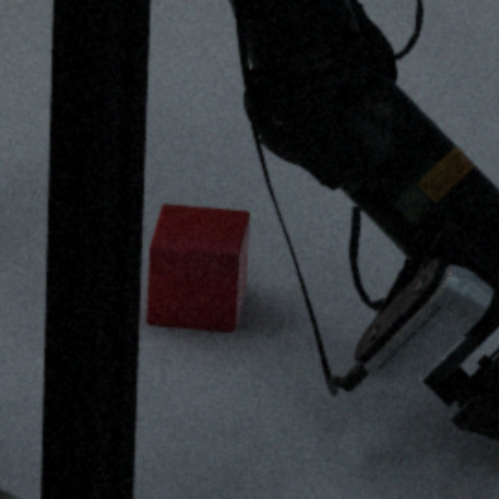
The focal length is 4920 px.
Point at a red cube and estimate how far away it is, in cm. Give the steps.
Position in the image: (182, 296)
Edges: (192, 328), (203, 207)
Apparent size = √((203 - 192)² + (328 - 207)²) = 121 px
Actual size ≈ 6.7 cm
Depth = focal length · actual size / apparent size = 4920 · 6.7 / 121 = 272.4 cm
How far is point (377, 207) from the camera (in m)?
2.455
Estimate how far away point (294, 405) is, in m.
2.561
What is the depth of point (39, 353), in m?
2.600
